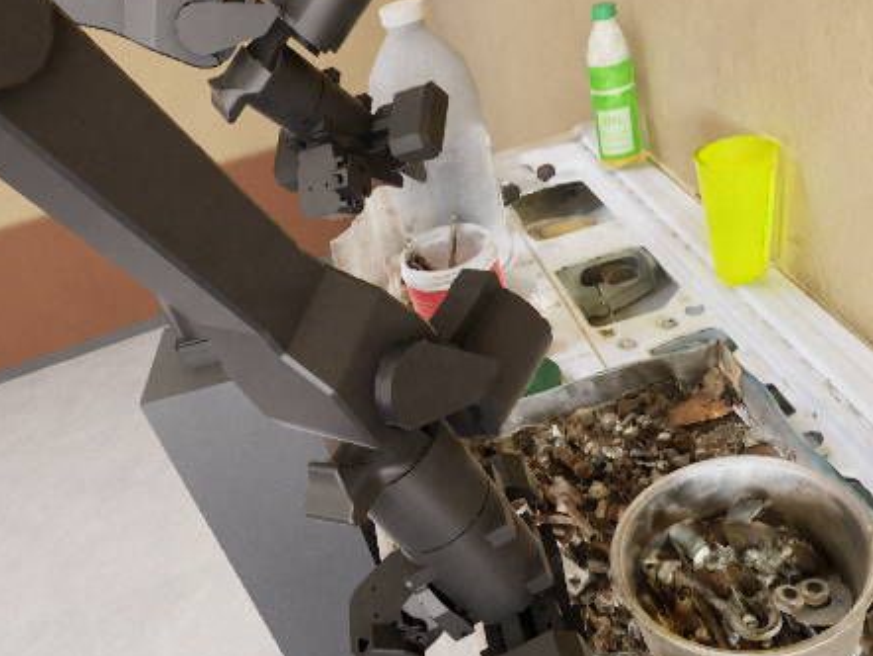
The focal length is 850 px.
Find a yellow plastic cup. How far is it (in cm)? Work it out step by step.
Pixel: (729, 218)
Edges: (736, 136), (736, 284)
Apparent size = 284 - 136 = 148 px
Actual size ≈ 13.8 cm
Distance = focal length * actual size / apparent size = 850 * 13.8 / 148 = 79.3 cm
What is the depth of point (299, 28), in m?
0.649
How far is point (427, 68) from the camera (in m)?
0.845
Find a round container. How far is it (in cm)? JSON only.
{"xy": [672, 496], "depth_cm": 50.7}
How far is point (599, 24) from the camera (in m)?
1.041
